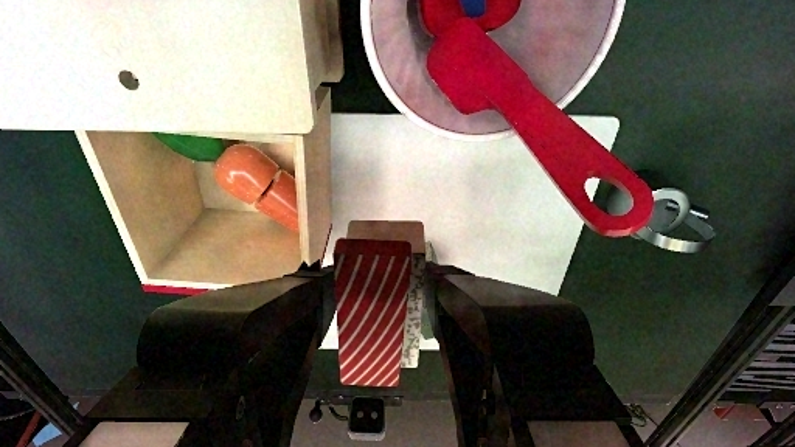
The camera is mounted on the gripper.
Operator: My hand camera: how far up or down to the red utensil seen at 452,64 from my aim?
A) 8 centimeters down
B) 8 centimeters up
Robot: B) 8 centimeters up
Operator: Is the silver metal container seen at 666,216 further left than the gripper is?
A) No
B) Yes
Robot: A) No
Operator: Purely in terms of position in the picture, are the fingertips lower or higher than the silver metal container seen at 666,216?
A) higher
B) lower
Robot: B) lower
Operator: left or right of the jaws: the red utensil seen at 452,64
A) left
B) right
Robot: B) right
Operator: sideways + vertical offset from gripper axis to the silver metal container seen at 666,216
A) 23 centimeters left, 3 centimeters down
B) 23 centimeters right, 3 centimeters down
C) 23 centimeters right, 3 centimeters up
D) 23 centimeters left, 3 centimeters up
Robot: B) 23 centimeters right, 3 centimeters down
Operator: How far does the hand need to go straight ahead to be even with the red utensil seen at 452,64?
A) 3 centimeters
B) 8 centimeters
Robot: B) 8 centimeters
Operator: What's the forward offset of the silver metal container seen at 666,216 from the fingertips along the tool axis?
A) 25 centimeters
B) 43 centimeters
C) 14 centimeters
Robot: C) 14 centimeters
